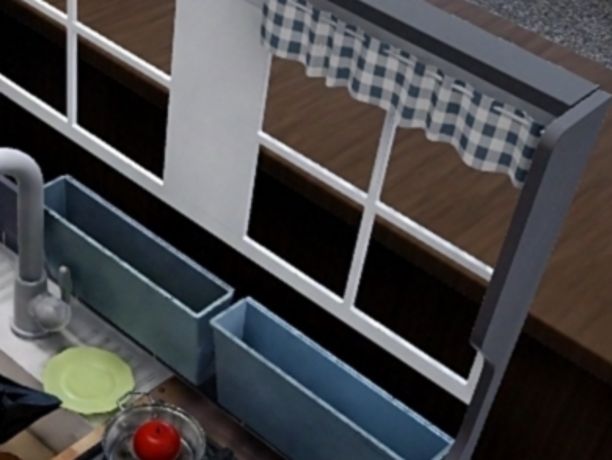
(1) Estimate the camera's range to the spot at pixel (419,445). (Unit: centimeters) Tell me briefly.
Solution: The depth of the spot at pixel (419,445) is 97.6 centimetres.
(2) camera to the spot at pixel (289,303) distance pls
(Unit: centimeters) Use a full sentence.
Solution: The estimated depth of the spot at pixel (289,303) from the camera is 124.6 centimetres.
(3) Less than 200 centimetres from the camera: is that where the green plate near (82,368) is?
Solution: yes
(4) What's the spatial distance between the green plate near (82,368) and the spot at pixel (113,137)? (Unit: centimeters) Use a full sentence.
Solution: Measured in 3D, the distance from the green plate near (82,368) to the spot at pixel (113,137) is 30.4 centimetres.
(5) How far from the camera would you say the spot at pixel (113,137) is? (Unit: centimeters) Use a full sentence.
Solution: The camera is separated from the spot at pixel (113,137) by 132.8 centimetres.
